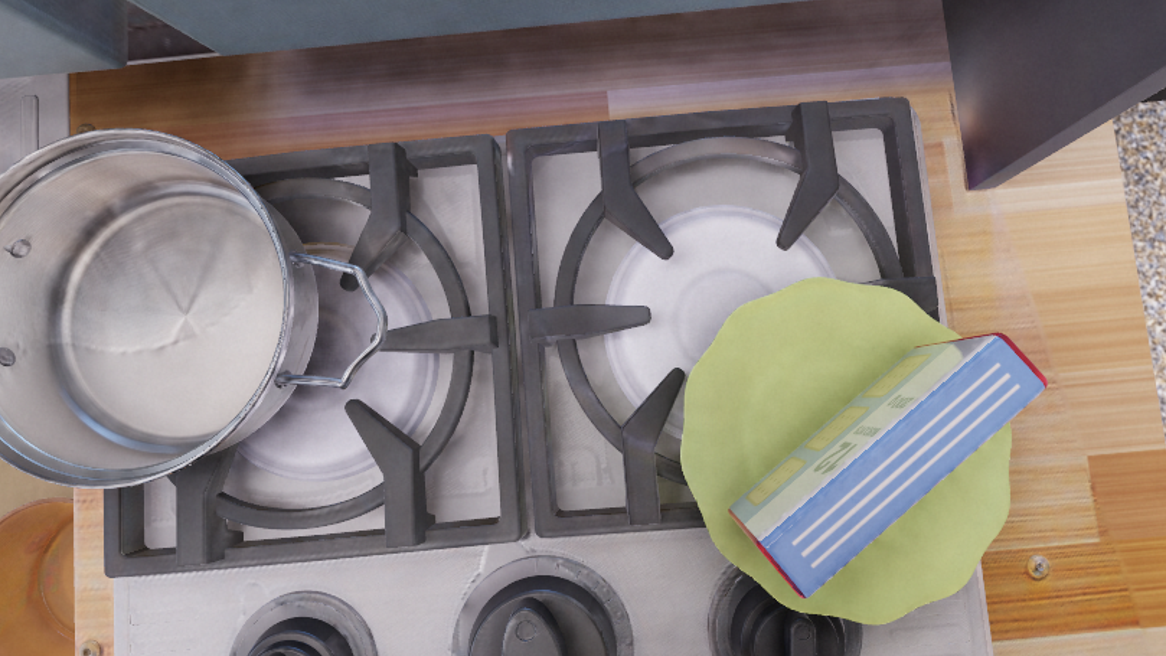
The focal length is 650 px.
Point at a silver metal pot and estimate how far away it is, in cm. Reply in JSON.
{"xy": [176, 343], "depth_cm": 20.6}
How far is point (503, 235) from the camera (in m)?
0.220
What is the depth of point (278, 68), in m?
0.247
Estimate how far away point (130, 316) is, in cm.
20.7
